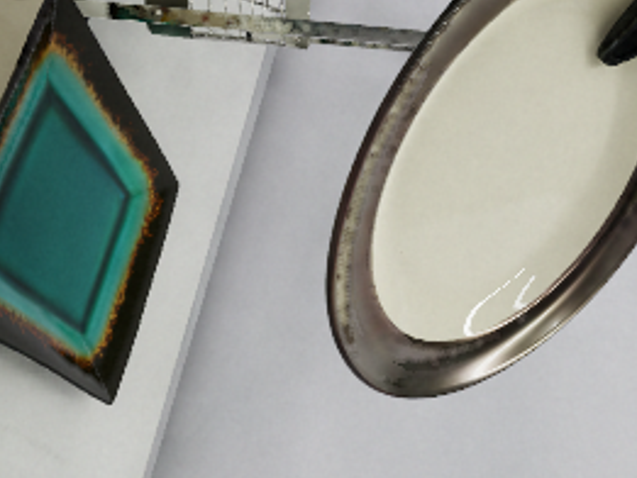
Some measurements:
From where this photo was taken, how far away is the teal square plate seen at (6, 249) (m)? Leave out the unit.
0.381
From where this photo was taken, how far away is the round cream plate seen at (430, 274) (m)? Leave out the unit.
0.269
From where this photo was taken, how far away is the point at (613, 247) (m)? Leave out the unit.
0.317
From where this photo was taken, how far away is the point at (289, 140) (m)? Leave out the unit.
0.846
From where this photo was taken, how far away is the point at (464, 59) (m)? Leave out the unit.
0.210
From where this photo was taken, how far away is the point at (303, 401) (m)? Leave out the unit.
0.642
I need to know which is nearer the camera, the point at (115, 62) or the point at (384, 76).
point at (115, 62)
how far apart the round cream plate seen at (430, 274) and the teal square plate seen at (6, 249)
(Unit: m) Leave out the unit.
0.256
